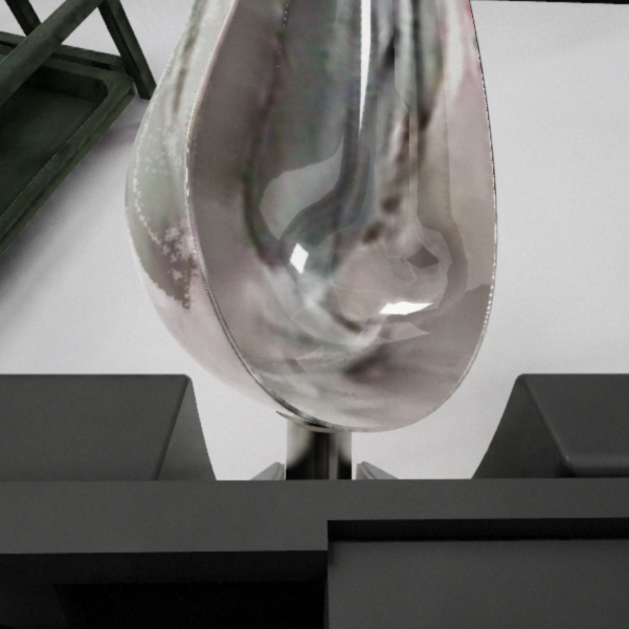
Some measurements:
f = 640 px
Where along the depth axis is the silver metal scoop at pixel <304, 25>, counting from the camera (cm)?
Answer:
Roughly 17 centimeters.
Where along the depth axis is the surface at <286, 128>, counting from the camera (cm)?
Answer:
Roughly 17 centimeters.
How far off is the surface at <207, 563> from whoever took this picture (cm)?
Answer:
Roughly 4 centimeters.
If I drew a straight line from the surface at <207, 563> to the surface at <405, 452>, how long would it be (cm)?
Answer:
Roughly 25 centimeters.
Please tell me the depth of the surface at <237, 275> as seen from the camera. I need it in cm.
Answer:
Roughly 16 centimeters.
